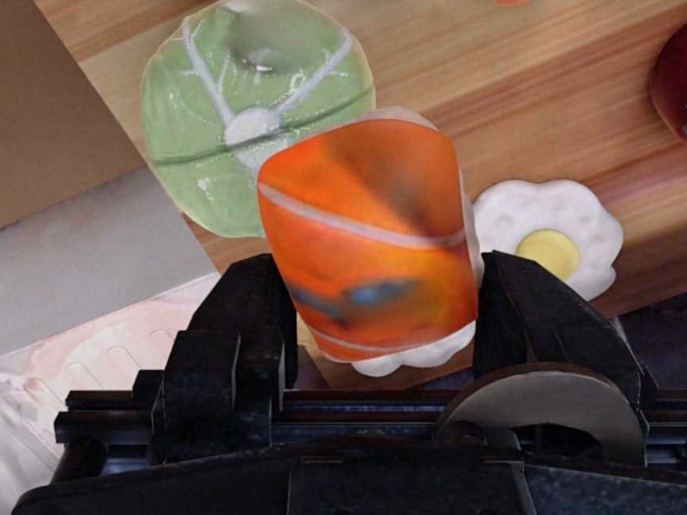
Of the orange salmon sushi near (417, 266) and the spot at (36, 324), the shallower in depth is the orange salmon sushi near (417, 266).
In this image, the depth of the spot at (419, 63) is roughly 10.9 in.
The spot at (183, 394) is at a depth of 5.0 in.
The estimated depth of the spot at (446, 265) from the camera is 5.9 in.
